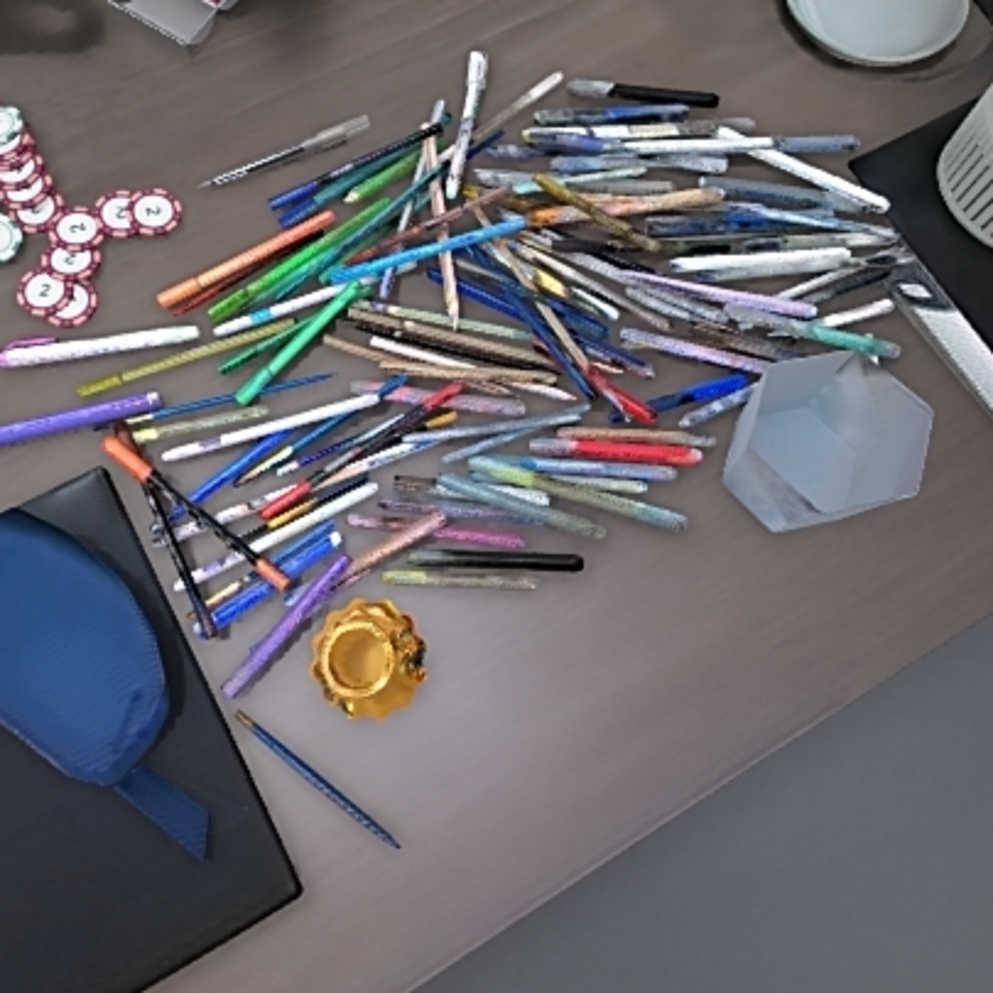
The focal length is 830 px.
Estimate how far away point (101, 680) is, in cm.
50.8
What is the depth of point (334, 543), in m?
0.557
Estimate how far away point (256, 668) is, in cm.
53.1
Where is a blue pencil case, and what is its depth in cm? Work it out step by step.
Position in the image: (72, 619)
Opposite edges: (19, 739), (112, 574)
Size in the image = √((112 − 19)² + (739 − 574)²) = 189 px
Real size ≈ 11.5 cm
Depth = focal length × real size / size in the image = 830 × 11.5 / 189 = 50.5 cm
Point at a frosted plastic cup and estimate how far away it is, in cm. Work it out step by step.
Position in the image: (844, 400)
Opposite edges: (808, 358), (843, 517)
Size in the image = √((843 − 808)² + (517 − 358)²) = 163 px
Real size ≈ 10.4 cm
Depth = focal length × real size / size in the image = 830 × 10.4 / 163 = 53.0 cm
